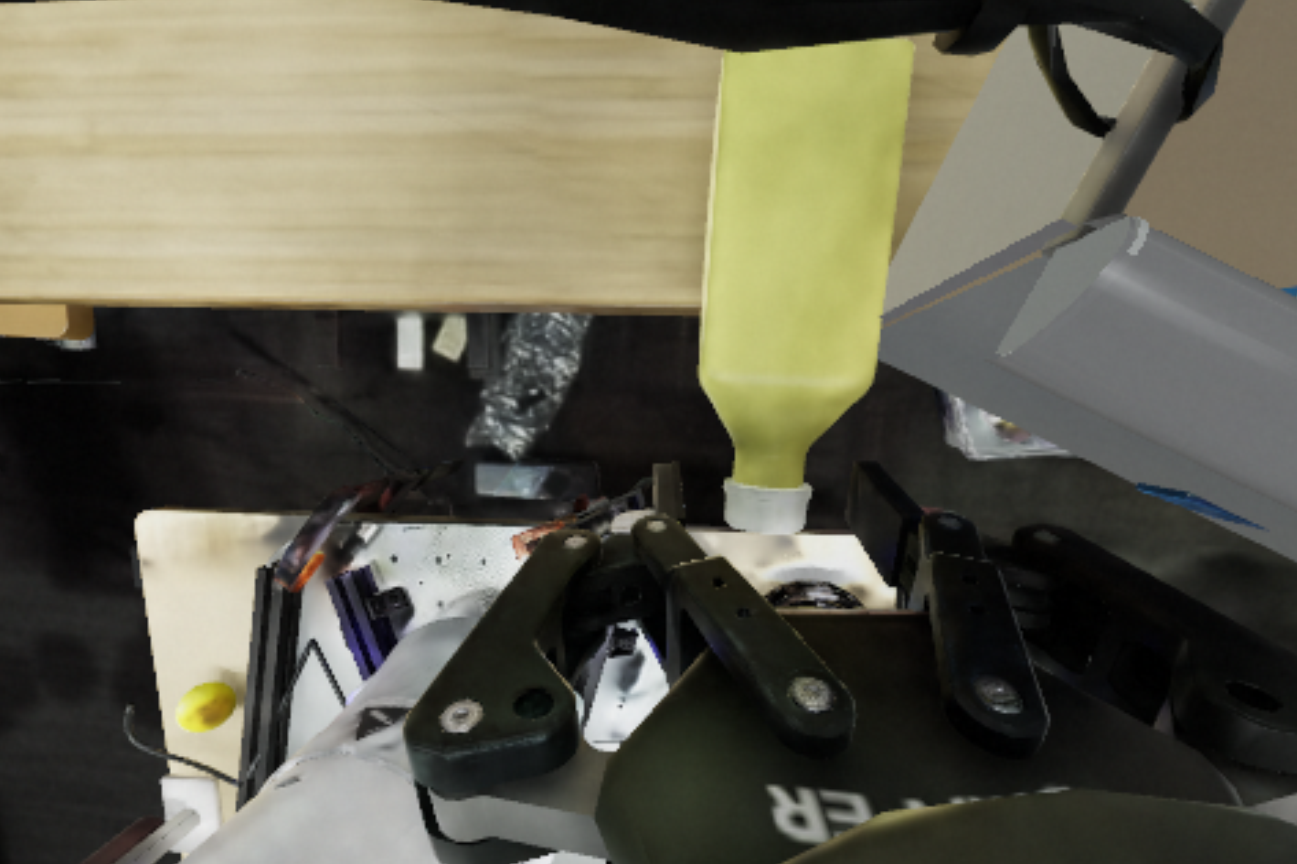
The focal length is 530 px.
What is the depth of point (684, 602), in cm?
9.6
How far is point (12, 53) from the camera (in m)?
0.193
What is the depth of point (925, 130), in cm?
17.5
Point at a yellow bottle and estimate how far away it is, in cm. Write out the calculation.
Location: (782, 127)
Endpoints: (705, 271), (885, 292)
Size in pixels = sqrt((885 - 705)^2 + (292 - 271)^2) = 181 px
Real size: about 4.9 cm
Depth = focal length * real size / size in pixels = 530 * 4.9 / 181 = 14.3 cm
